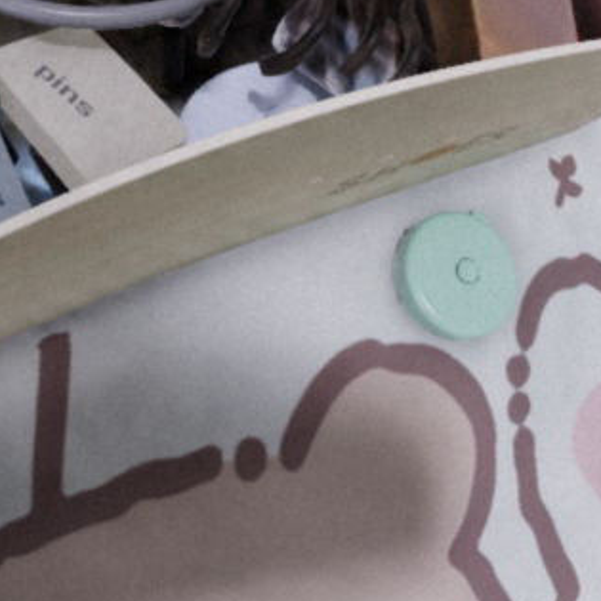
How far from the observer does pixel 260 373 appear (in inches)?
7.85

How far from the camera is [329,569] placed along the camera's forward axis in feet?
0.626

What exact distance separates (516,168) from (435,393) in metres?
0.112

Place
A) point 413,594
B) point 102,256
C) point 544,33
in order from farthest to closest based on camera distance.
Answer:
1. point 413,594
2. point 544,33
3. point 102,256

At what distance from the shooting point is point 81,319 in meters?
0.190

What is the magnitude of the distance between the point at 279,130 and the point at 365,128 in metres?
0.026

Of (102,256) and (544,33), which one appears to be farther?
(544,33)

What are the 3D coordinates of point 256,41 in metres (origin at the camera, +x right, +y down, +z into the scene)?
(-0.011, -0.089, 0.181)

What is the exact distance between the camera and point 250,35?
0.592 ft

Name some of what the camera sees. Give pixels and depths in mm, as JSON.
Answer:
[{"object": "mint green tape measure", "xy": [439, 258], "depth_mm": 210}]

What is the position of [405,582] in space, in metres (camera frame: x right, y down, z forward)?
(0.044, 0.105, 0.197)

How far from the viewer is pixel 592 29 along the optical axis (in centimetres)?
21.2

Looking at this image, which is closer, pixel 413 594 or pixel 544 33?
pixel 544 33

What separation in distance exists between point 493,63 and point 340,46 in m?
0.064

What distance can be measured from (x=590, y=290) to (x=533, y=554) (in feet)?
0.384

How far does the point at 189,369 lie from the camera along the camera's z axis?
19.4cm

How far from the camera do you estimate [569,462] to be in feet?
0.731

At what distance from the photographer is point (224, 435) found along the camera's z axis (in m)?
0.191
